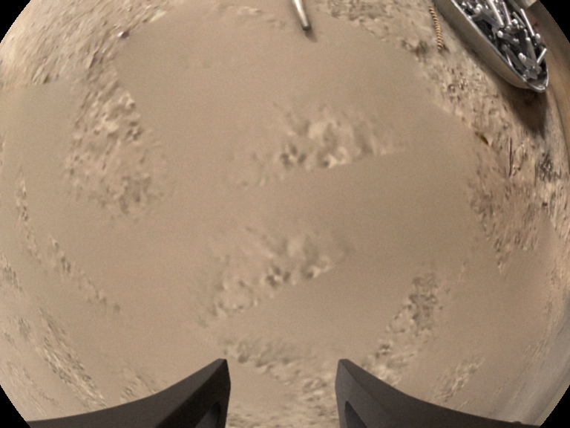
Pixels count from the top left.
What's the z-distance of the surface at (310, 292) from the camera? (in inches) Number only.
5.8
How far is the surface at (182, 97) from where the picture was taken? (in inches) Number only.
5.2
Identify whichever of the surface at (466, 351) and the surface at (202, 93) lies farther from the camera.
surface at (466, 351)
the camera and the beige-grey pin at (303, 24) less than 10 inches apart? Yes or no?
Yes.
